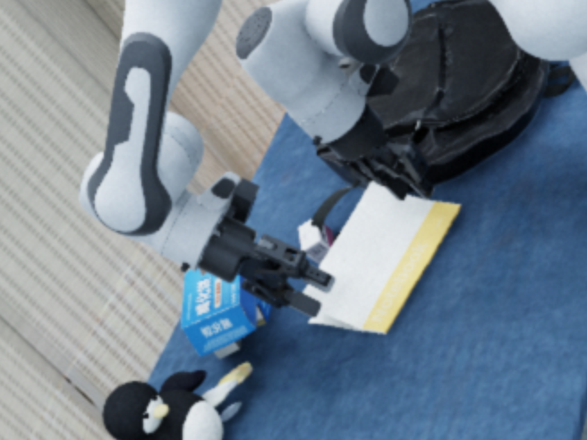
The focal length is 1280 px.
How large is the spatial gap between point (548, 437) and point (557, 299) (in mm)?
193

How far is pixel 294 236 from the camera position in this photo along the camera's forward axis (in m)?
1.917

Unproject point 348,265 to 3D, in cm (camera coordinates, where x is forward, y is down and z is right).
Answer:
(172.6, 6.1, 7.3)

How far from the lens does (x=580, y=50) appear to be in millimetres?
1259

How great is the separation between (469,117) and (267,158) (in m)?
0.466

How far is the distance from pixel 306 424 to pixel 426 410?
178 mm

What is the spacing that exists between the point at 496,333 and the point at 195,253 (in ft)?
1.231

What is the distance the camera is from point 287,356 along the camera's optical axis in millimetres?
1726

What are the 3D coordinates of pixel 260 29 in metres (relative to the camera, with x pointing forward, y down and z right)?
(1.530, -0.230, -0.040)

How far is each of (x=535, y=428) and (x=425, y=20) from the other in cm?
78.8

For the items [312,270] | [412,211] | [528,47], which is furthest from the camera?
[412,211]

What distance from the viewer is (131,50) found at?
1.380 meters

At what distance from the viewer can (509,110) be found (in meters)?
1.744

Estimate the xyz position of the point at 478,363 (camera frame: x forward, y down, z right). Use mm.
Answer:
(1501, 167, 215)

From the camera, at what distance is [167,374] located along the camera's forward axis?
1865 millimetres

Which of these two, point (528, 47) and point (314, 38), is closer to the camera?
point (528, 47)

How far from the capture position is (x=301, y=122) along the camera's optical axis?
1.603 meters

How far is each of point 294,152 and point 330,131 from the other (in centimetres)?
48.9

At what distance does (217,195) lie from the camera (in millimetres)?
1605

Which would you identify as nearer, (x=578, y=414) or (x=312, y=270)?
(x=578, y=414)

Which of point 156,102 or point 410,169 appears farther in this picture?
point 410,169

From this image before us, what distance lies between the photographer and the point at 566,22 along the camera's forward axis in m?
1.228

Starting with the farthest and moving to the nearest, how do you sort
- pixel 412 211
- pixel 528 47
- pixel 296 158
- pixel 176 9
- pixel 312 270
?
pixel 296 158
pixel 412 211
pixel 312 270
pixel 176 9
pixel 528 47
